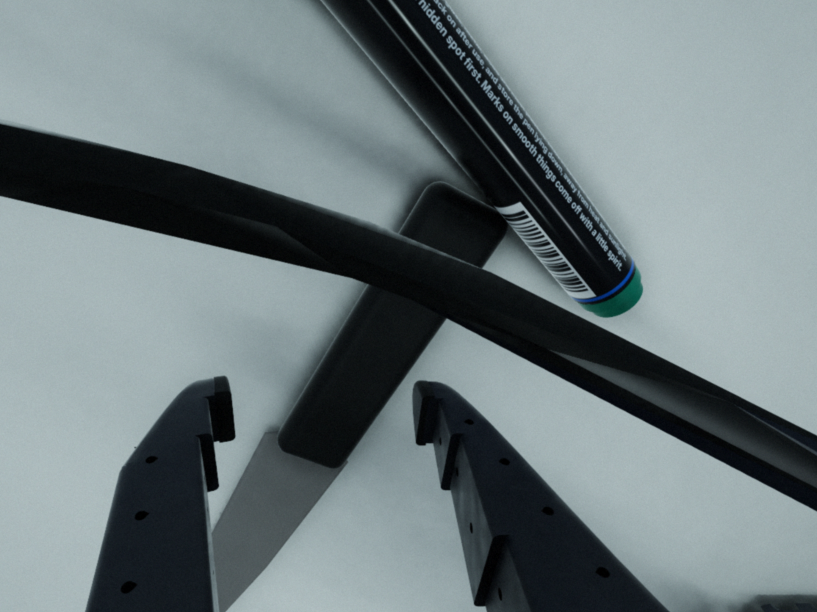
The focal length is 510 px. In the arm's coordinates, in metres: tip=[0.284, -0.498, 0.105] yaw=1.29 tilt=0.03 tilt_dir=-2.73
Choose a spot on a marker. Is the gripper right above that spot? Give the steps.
Marker: pixel (502, 168)
Spot straight below the gripper: (352, 321)
Offset right in the image ≈ 0.027 m
Offset up in the image ≈ 0.043 m
Image right, in the arm's axes = (cos(yaw), sin(yaw)) = (cos(1.29), sin(1.29)) = (0.277, 0.961)
Image up, in the arm's axes = (-sin(yaw), cos(yaw)) = (-0.961, 0.277)
Move = offset right × image right + offset up × image up = 0.027 × (0.277, 0.961) + 0.043 × (-0.961, 0.277) = (-0.034, 0.038) m
Goal = tip + move = (0.284, -0.498) + (-0.034, 0.038) = (0.250, -0.460) m
Length of the move = √((-0.034)² + 0.038²) = 0.051 m
Lined up (within 0.02 m)? 0.051 ≥ 0.02, so no
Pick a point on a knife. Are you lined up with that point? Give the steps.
Knife: pixel (347, 401)
Spot straight below the gripper: (352, 321)
Offset right in the image ≈ 0.001 m
Offset up in the image ≈ -0.025 m
Image right, in the arm's axes = (cos(yaw), sin(yaw)) = (cos(1.29), sin(1.29)) = (0.277, 0.961)
Image up, in the arm's axes = (-sin(yaw), cos(yaw)) = (-0.961, 0.277)
Move = offset right × image right + offset up × image up = 0.001 × (0.277, 0.961) + (-0.025) × (-0.961, 0.277) = (0.024, -0.006) m
Goal = tip + move = (0.284, -0.498) + (0.024, -0.006) = (0.308, -0.504) m
Length of the move = √(0.024² + (-0.006)²) = 0.025 m
Lined up (within 0.02 m)? 0.025 ≥ 0.02, so no
